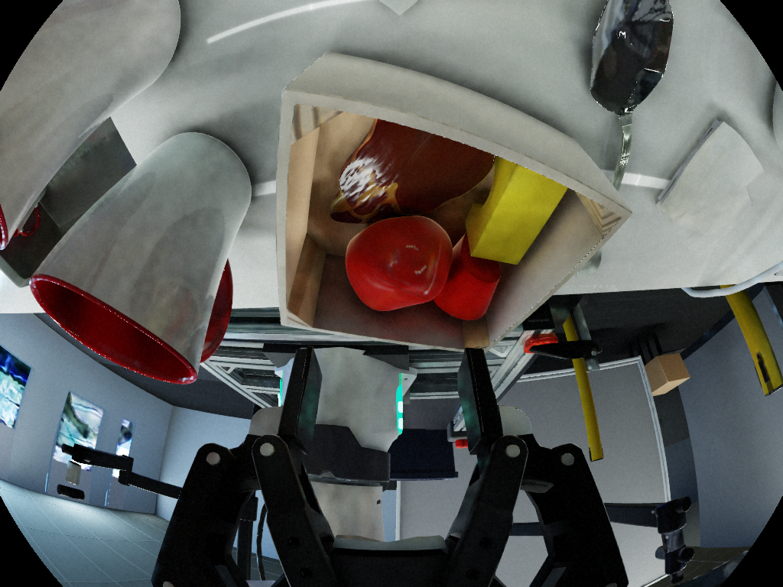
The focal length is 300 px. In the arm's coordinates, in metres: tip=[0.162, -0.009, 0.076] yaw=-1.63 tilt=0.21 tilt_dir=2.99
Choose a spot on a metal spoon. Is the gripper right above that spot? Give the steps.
Metal spoon: pixel (628, 67)
Where the gripper would land: (391, 282)
Offset right in the image ≈ 0.115 m
Offset up in the image ≈ 0.109 m
Image right, in the arm's axes = (cos(yaw), sin(yaw)) = (cos(-1.63), sin(-1.63)) = (-0.059, -0.998)
Image up, in the arm's axes = (-sin(yaw), cos(yaw)) = (0.998, -0.059)
Move = offset right * image right + offset up * image up = 0.115 * (-0.059, -0.998) + 0.109 * (0.998, -0.059) = (0.102, -0.121) m
Target = tip + move = (0.162, -0.009) + (0.102, -0.121) = (0.264, -0.130) m
Distance to move = sqrt(0.102^2 + (-0.121)^2) = 0.158 m
Lined up (within 0.02 m)? 0.158 >= 0.02, so no
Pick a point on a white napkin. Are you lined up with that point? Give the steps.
White napkin: pixel (713, 174)
Where the gripper would land: (391, 282)
Offset right in the image ≈ 0.222 m
Offset up in the image ≈ 0.071 m
Image right, in the arm's axes = (cos(yaw), sin(yaw)) = (cos(-1.63), sin(-1.63)) = (-0.059, -0.998)
Image up, in the arm's axes = (-sin(yaw), cos(yaw)) = (0.998, -0.059)
Move = offset right * image right + offset up * image up = 0.222 * (-0.059, -0.998) + 0.071 * (0.998, -0.059) = (0.058, -0.226) m
Target = tip + move = (0.162, -0.009) + (0.058, -0.226) = (0.220, -0.235) m
Distance to move = sqrt(0.058^2 + (-0.226)^2) = 0.233 m
Lined up (within 0.02 m)? 0.233 >= 0.02, so no
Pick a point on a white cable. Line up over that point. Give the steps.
White cable: pixel (703, 293)
Where the gripper would land: (391, 282)
Offset right in the image ≈ 0.358 m
Offset up in the image ≈ -0.063 m
Image right, in the arm's axes = (cos(yaw), sin(yaw)) = (cos(-1.63), sin(-1.63)) = (-0.059, -0.998)
Image up, in the arm's axes = (-sin(yaw), cos(yaw)) = (0.998, -0.059)
Move = offset right * image right + offset up * image up = 0.358 * (-0.059, -0.998) + (-0.063) * (0.998, -0.059) = (-0.084, -0.354) m
Target = tip + move = (0.162, -0.009) + (-0.084, -0.354) = (0.078, -0.363) m
Distance to move = sqrt((-0.084)^2 + (-0.354)^2) = 0.364 m
Already lined up (within 0.02 m)? 0.364 >= 0.02, so no
